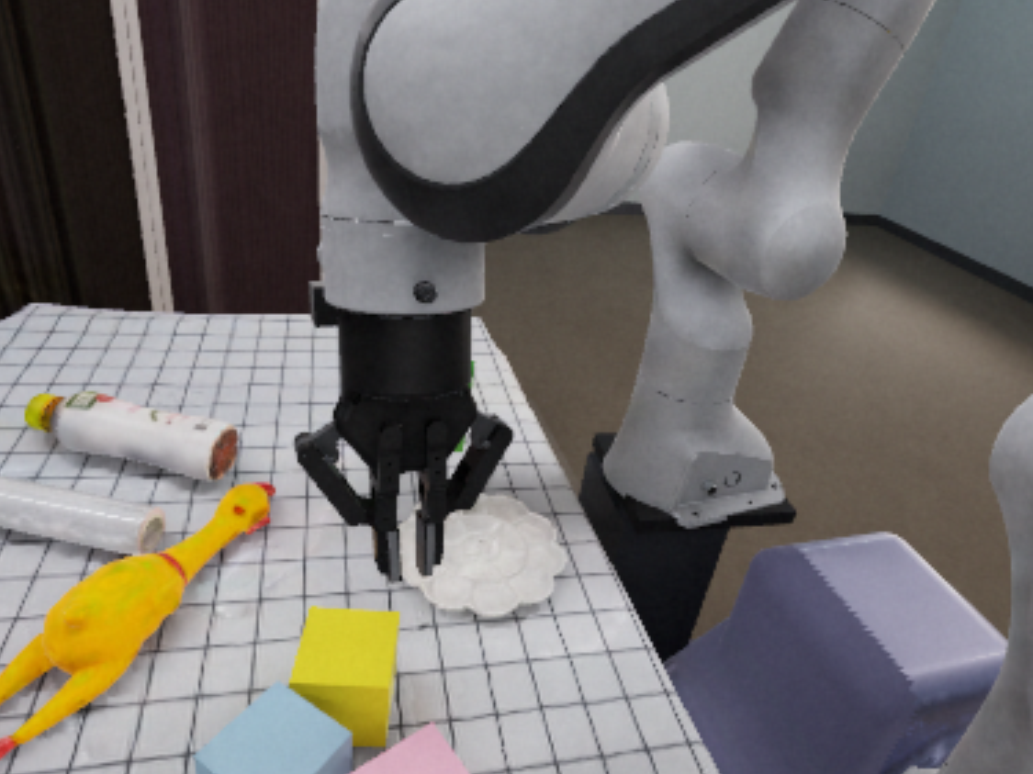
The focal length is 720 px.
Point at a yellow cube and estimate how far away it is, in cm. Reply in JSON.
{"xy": [345, 654], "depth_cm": 53.4}
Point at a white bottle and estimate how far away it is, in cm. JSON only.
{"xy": [139, 433], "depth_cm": 75.4}
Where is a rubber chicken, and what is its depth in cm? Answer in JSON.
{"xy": [119, 599], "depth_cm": 55.8}
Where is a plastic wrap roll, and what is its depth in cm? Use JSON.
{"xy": [114, 524], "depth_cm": 65.5}
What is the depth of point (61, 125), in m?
1.109
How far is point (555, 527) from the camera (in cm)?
79.5
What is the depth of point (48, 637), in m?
0.538
